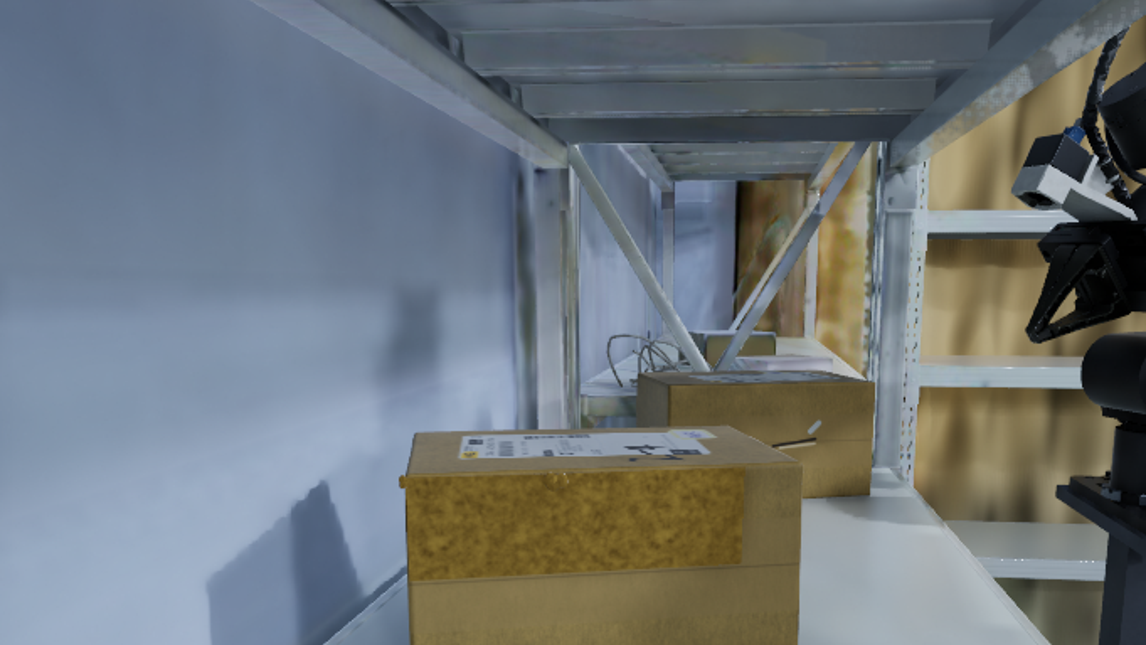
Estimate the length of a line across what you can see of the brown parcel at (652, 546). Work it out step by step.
Actual span ≈ 19.1 cm
Edges: (407, 561), (801, 537)
Span in pixels = √((801 − 407)² + (561 − 537)²) = 395 px
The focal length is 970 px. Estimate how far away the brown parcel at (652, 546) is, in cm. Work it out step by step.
Depth = focal length × actual span / span in pixels = 970 × 19.1 / 395 = 46.9 cm
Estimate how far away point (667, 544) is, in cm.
46.9
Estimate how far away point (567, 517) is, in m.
0.456
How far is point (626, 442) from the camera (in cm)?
53.6
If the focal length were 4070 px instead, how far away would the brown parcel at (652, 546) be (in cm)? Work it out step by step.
Depth = focal length × actual span / span in pixels = 4070 × 19.1 / 395 = 196.8 cm
